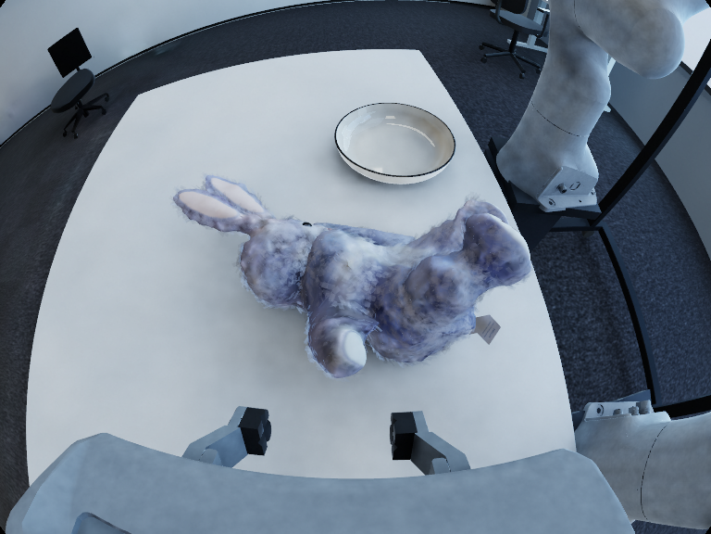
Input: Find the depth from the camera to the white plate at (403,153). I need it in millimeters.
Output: ~435 millimeters
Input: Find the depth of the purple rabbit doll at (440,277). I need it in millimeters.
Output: ~199 millimeters
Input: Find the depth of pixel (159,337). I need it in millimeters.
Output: ~313 millimeters
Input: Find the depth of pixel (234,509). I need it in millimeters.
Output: ~63 millimeters
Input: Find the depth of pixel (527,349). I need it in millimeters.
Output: ~304 millimeters
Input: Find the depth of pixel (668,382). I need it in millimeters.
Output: ~872 millimeters
